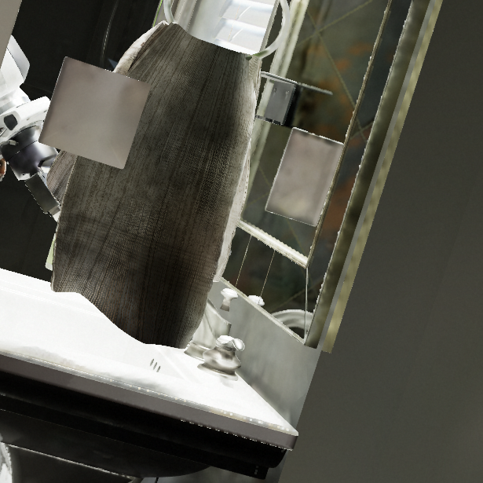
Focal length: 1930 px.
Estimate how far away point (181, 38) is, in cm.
255.0
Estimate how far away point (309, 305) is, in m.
2.654
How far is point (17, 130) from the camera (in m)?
2.952
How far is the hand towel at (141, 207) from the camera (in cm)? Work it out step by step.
Physical size ≈ 38.8 cm
Edges: (99, 310), (210, 42)
Size in pixels = sqrt((210 - 99)^2 + (310 - 42)^2) = 290 px
Distance = focal length * physical size / size in pixels = 1930 * 38.8 / 290 = 258.2 cm
